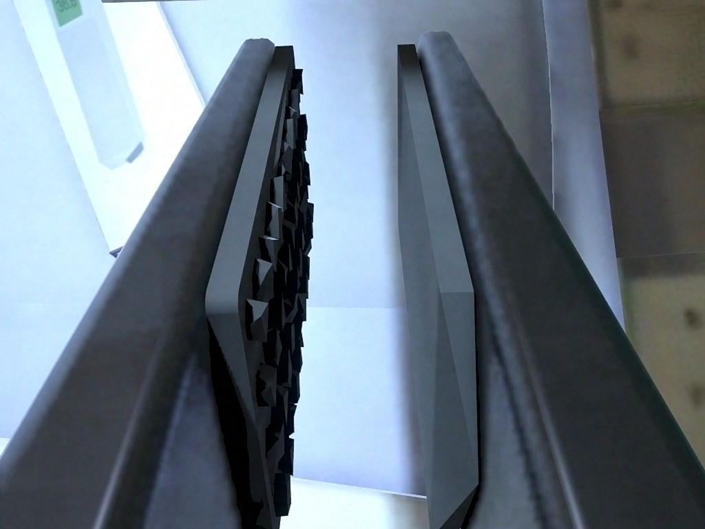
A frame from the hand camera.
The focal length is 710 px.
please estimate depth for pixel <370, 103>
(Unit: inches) 10.9
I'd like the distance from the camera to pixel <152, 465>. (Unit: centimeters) 3.2
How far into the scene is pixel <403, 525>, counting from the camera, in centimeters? 20.0
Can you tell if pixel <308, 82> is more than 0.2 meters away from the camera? Yes.
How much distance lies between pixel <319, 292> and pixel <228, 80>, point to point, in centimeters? 19.4
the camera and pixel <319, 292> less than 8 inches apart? No.
